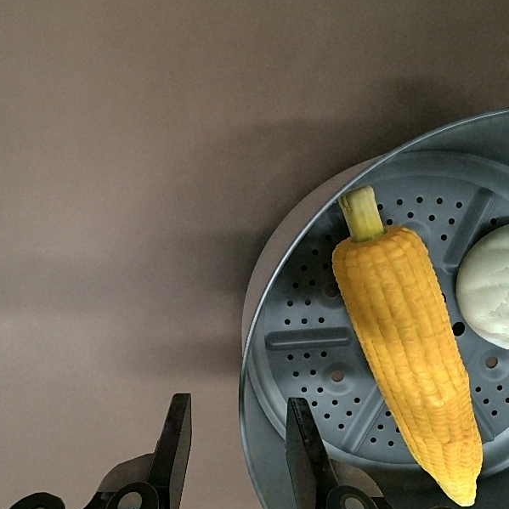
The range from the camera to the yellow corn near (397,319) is 14.6 cm.
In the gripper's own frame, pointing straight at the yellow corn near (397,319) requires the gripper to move up.
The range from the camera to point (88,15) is 18.3 cm.
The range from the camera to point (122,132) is 19.1 cm.
